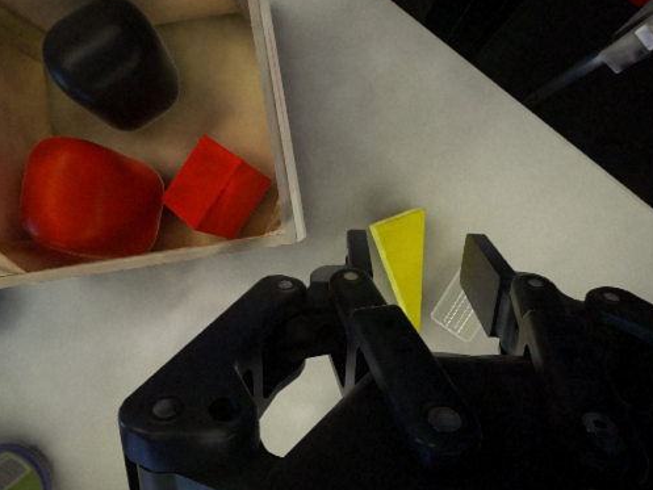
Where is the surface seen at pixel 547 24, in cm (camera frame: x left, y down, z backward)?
(-49.1, -49.2, -96.2)

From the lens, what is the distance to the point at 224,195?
0.682ft

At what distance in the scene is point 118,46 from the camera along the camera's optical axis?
0.189 metres

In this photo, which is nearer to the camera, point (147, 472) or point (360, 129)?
point (147, 472)

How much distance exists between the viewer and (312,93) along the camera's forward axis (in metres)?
0.243

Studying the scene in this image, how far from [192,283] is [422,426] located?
19.7 cm

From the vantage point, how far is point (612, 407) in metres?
0.078

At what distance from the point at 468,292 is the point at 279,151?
0.303 feet

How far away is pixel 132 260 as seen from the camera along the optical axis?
0.187 metres

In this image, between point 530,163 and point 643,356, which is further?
point 530,163

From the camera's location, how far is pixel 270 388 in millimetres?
118

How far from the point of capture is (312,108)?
0.798 feet

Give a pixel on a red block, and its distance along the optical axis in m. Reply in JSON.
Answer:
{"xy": [201, 202], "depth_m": 0.208}

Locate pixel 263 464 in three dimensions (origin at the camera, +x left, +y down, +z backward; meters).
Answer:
(0.011, 0.038, -0.081)

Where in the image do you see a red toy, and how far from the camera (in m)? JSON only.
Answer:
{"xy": [88, 179], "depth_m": 0.198}

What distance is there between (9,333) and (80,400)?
2.11 inches

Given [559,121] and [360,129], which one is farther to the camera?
[559,121]

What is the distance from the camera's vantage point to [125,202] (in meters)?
0.208

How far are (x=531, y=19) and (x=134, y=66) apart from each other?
3.383 feet

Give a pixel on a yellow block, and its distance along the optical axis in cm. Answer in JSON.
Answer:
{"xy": [401, 243], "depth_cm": 21.7}
